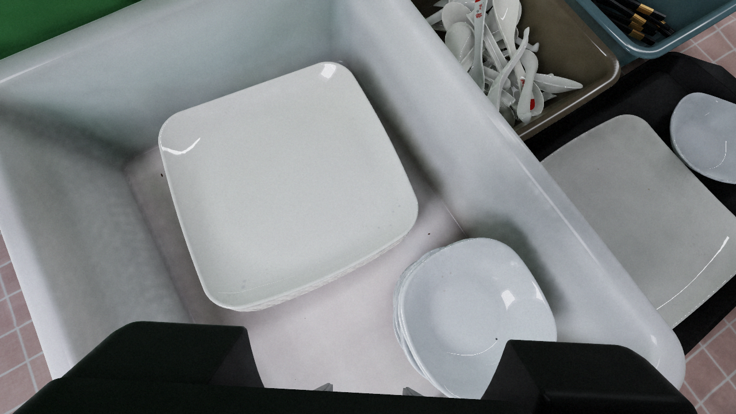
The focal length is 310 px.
What is the Euclidean distance between the white spoon at (499, 84) and the surface at (631, 31)?
Roughly 320 millimetres.
What's the z-distance of the white spoon at (499, 84) from the camera?
Roughly 353 millimetres.
What's the length of the vector from the surface at (146, 61) to the surface at (15, 21)?
Roughly 94 millimetres.
Taking the surface at (700, 410) as the reference, how far behind it is the surface at (639, 39) in depth?
Roughly 131 millimetres.
What is the distance between the camera and the surface at (575, 139)?
Roughly 416 millimetres.
Checking: how far is the surface at (146, 61) from my camera right now?
Roughly 325 millimetres.
Checking: how far is the surface at (15, 21) from my camera right now?
Roughly 272 millimetres.
